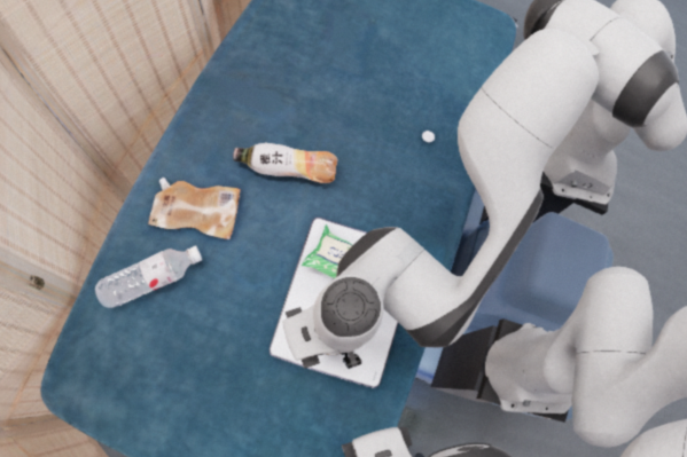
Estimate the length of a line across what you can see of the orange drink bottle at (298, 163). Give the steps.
Real size ≈ 19.9 cm
Endpoints: (240, 154), (336, 169)
Size in the image = √((336 − 240)² + (169 − 154)²) = 97 px
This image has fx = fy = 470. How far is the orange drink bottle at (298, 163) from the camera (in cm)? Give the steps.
Distance = focal length × real size ÷ size in the image = 470 × 19.9 ÷ 97 = 96.4 cm
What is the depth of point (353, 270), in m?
0.554
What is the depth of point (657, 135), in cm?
70.1
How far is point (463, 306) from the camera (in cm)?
55.9
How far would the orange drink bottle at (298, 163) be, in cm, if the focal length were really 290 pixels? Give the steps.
Distance = focal length × real size ÷ size in the image = 290 × 19.9 ÷ 97 = 59.5 cm
